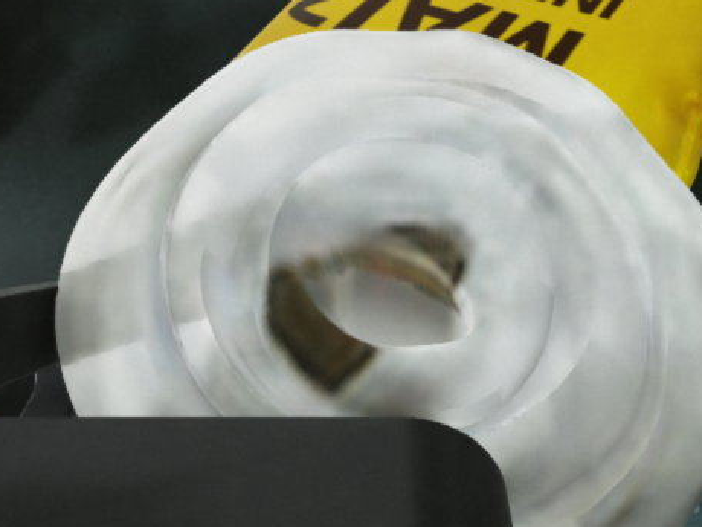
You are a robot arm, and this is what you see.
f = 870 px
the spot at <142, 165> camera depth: 11.8 centimeters
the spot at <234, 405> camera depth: 10.1 centimeters
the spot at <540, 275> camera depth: 11.1 centimeters
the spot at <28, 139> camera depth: 55.2 centimeters
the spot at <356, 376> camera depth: 10.3 centimeters
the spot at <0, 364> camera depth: 9.7 centimeters
